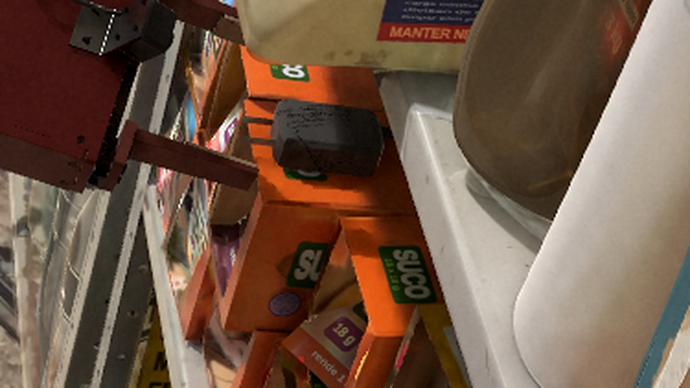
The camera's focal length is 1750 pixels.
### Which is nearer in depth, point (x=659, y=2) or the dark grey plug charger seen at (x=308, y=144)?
point (x=659, y=2)

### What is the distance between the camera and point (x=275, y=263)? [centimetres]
about 101.0cm

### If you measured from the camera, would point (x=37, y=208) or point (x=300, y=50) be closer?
point (x=300, y=50)

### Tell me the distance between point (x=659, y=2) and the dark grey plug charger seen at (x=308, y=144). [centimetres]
about 43.8cm

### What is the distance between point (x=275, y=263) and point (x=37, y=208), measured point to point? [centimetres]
about 80.0cm

